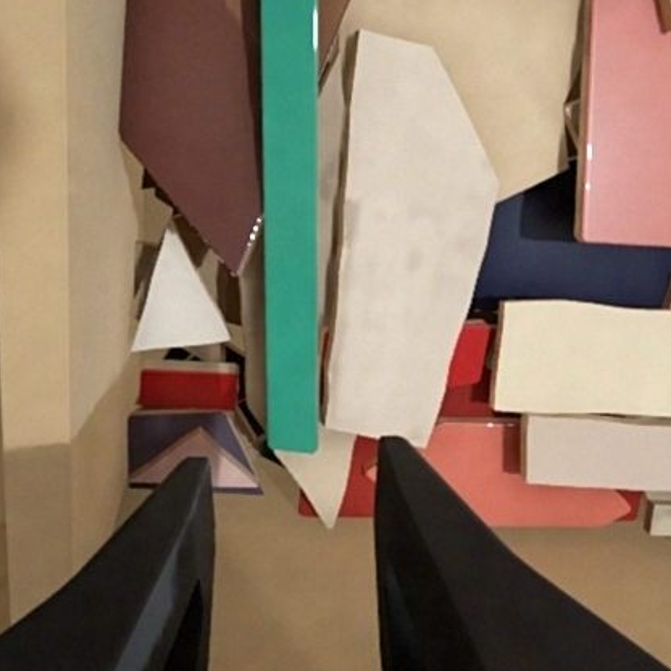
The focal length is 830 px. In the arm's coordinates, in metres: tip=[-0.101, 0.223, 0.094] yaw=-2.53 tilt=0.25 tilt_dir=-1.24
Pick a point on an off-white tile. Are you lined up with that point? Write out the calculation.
Off-white tile: at (426, 262)
Going straight down, the gripper lands at: (279, 363)
Error right in the picture ≈ 0.028 m
Error up in the picture ≈ 0.015 m
Picture right, in the arm's axes = (cos(yaw), sin(yaw)) = (cos(-2.53), sin(-2.53)) = (-0.819, -0.574)
Picture up, in the arm's axes = (-sin(yaw), cos(yaw)) = (0.574, -0.819)
Move = error right · picture right + error up · picture up = 0.028 · (-0.819, -0.574) + 0.015 · (0.574, -0.819) = (-0.014, -0.028) m
Target = tip + move = (-0.101, 0.223) + (-0.014, -0.028) = (-0.115, 0.195) m
Length of the move = √((-0.014)² + (-0.028)²) = 0.031 m
Lined up (within 0.02 m)? 0.031 ≥ 0.02, so no
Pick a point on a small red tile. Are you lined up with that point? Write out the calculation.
Small red tile: at (191, 383)
Going straight down, the gripper lands at: (279, 363)
Error right in the picture ≈ -0.017 m
Error up in the picture ≈ -0.012 m
Picture right, in the arm's axes = (cos(yaw), sin(yaw)) = (cos(-2.53), sin(-2.53)) = (-0.819, -0.574)
Picture up, in the arm's axes = (-sin(yaw), cos(yaw)) = (0.574, -0.819)
Move = error right · picture right + error up · picture up = -0.017 · (-0.819, -0.574) + (-0.012) · (0.574, -0.819) = (0.007, 0.020) m
Target = tip + move = (-0.101, 0.223) + (0.007, 0.020) = (-0.094, 0.243) m
Length of the move = √(0.007² + 0.020²) = 0.021 m
Lined up (within 0.02 m)? 0.021 ≥ 0.02, so no
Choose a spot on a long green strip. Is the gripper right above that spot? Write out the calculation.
Long green strip: at (283, 221)
Going straight down, the gripper lands at: (279, 363)
Error right in the picture ≈ 0.001 m
Error up in the picture ≈ 0.024 m
Picture right, in the arm's axes = (cos(yaw), sin(yaw)) = (cos(-2.53), sin(-2.53)) = (-0.819, -0.574)
Picture up, in the arm's axes = (-sin(yaw), cos(yaw)) = (0.574, -0.819)
Move = error right · picture right + error up · picture up = 0.001 · (-0.819, -0.574) + 0.024 · (0.574, -0.819) = (0.013, -0.020) m
Target = tip + move = (-0.101, 0.223) + (0.013, -0.020) = (-0.088, 0.203) m
Length of the move = √(0.013² + (-0.020)²) = 0.024 m
Lined up (within 0.02 m)? 0.024 ≥ 0.02, so no
